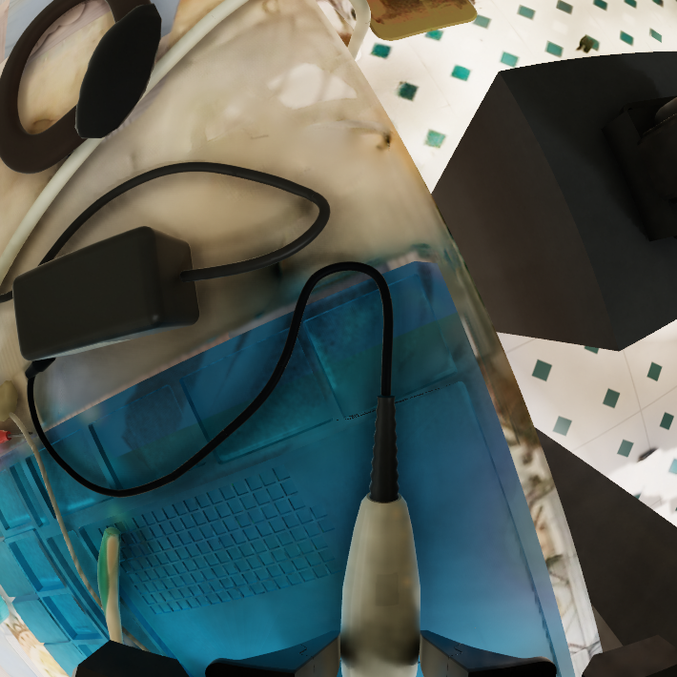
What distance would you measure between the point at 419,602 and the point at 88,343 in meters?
0.160

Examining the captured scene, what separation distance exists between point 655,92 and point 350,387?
0.223 m

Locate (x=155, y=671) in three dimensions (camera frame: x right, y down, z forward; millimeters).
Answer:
(-55, 92, 79)

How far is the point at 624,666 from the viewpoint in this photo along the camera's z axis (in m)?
0.065

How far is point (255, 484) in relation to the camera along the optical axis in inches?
6.40

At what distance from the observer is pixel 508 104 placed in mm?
154

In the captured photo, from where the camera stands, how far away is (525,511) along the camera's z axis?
0.151 m

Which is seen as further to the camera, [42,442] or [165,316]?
[42,442]

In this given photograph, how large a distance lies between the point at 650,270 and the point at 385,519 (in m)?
0.162

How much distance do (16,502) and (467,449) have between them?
0.827ft

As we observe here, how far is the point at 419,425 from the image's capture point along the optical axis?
0.155 m

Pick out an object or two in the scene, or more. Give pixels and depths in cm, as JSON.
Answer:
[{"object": "black power cable", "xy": [388, 335], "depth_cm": 13.9}, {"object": "black power adapter", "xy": [147, 279], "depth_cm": 12.3}]

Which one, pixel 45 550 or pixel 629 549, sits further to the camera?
pixel 629 549

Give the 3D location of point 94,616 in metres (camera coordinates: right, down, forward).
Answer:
(-0.151, 0.161, 0.171)

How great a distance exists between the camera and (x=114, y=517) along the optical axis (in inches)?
6.63

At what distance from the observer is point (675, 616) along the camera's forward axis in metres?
0.210

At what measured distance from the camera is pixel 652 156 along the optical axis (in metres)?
0.116
